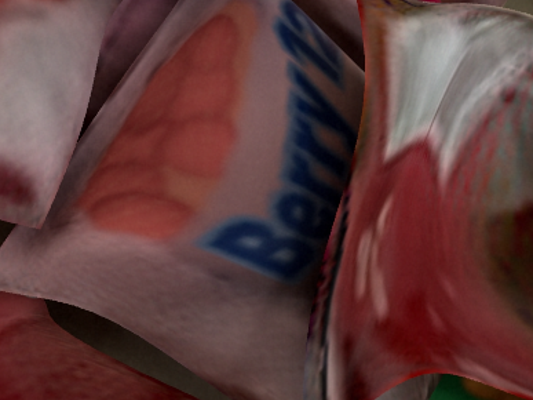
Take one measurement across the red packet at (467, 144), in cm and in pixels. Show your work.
Real span ≈ 7.5 cm
Opposite edges: (467, 3), (467, 377)
Apparent span = 377 - 3 = 374 px
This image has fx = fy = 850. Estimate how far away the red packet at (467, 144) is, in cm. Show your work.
Depth = focal length · real span / apparent span = 850 · 7.5 / 374 = 17.0 cm
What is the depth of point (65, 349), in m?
0.160
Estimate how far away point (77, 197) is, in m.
0.167
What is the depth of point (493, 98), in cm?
17.7
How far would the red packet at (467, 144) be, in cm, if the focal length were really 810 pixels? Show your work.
Depth = focal length · real span / apparent span = 810 · 7.5 / 374 = 16.2 cm
